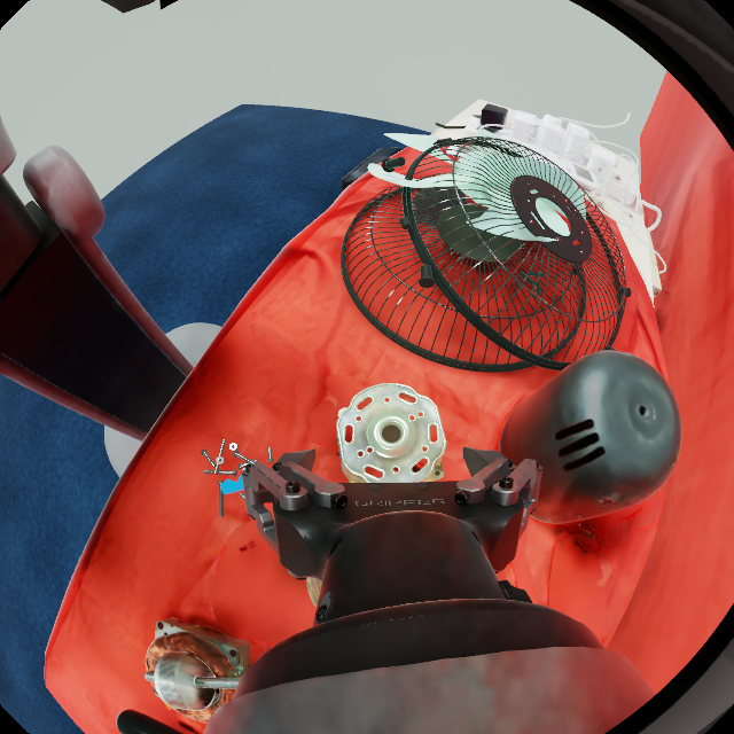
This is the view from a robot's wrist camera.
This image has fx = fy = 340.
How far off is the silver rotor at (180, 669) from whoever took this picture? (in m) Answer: 0.129 meters.
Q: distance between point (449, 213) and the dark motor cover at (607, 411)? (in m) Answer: 0.249 meters.
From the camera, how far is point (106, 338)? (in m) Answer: 0.398 meters.
